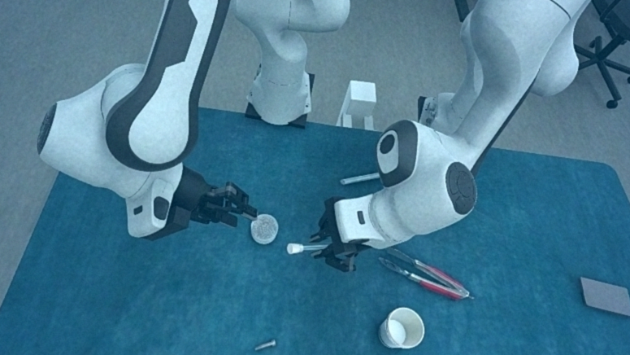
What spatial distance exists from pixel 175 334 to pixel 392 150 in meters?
0.567

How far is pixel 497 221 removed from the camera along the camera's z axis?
3.350 ft

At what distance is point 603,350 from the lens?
892mm

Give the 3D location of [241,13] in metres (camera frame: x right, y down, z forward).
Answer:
(-0.151, -0.335, 0.775)

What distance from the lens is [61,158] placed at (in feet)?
1.507

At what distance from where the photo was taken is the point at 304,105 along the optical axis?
1.058 m

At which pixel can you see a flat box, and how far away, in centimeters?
(612, 301), 94.4 centimeters

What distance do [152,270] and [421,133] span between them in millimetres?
629

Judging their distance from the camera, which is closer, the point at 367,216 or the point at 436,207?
the point at 436,207

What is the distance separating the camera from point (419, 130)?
57.4 cm

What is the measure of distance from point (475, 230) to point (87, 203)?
0.949 metres

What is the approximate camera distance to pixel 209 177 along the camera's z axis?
0.957 meters

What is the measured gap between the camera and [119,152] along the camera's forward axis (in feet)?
1.374

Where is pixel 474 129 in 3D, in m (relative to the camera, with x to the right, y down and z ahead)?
(0.254, -0.076, 0.617)

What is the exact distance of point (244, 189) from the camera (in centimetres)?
95.5

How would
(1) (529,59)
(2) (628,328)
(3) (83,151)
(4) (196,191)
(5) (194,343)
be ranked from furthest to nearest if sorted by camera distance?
(2) (628,328)
(5) (194,343)
(4) (196,191)
(1) (529,59)
(3) (83,151)

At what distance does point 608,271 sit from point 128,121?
115.2 centimetres

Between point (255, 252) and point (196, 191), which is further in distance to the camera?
point (255, 252)
